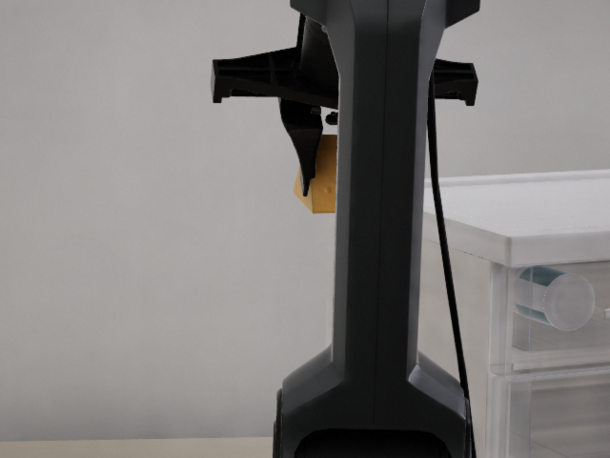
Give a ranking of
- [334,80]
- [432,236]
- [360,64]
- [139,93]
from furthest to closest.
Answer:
[139,93], [432,236], [334,80], [360,64]

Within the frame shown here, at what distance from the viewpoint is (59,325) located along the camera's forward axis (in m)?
1.891

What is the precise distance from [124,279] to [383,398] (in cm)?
76.7

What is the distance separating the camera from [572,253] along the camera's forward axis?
1.496m

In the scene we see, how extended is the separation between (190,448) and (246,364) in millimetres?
84

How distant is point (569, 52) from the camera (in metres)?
1.915

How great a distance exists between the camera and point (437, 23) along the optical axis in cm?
110.4

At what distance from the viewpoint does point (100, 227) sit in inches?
74.14

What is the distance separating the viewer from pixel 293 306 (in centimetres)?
191.6

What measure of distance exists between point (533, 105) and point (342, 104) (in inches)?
32.61

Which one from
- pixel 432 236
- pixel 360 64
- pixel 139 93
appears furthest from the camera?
pixel 139 93

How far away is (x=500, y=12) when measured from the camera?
190.2 cm

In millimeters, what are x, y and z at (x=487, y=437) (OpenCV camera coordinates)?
(115, 132, 1513)

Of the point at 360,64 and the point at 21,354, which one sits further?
the point at 21,354

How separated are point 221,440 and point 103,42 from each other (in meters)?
0.331

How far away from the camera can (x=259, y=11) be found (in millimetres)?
1874

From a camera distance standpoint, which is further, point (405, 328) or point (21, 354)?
point (21, 354)

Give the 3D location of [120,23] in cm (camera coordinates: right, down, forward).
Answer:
(-14.3, -16.0, 186.0)

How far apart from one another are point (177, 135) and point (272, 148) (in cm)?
7.6

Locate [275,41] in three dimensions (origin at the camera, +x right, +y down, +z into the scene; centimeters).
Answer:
(-2.3, -14.7, 187.9)

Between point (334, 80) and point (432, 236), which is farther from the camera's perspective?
point (432, 236)

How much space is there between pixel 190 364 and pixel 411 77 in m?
0.850

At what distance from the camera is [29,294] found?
6.180 feet
